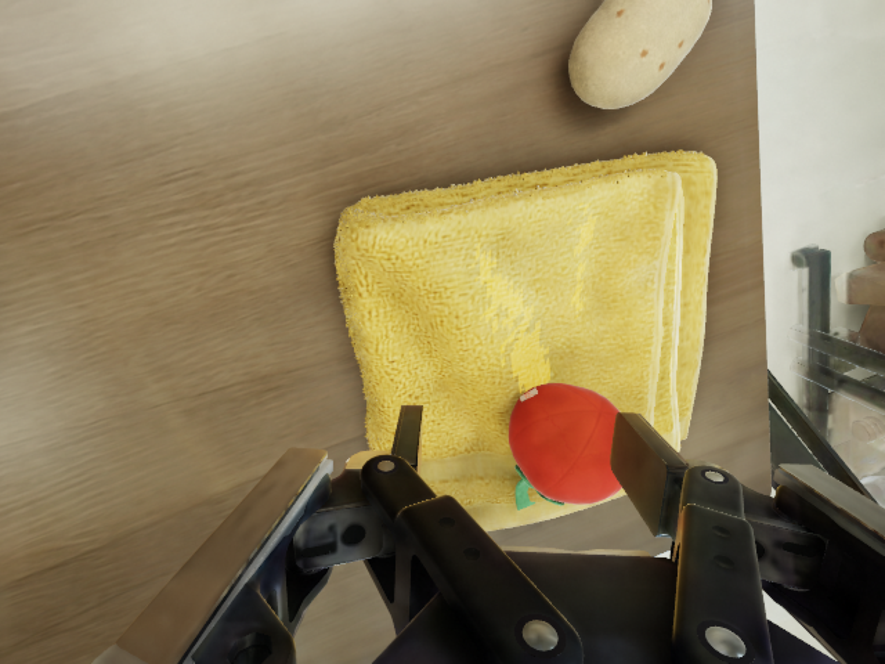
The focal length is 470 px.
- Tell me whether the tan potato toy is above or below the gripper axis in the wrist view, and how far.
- 12.3 cm up
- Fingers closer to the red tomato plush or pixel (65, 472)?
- The red tomato plush
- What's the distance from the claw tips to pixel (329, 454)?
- 11.8 cm
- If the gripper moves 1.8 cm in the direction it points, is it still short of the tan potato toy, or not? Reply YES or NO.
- YES
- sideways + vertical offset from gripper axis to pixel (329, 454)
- 8.3 cm left; 4.8 cm down
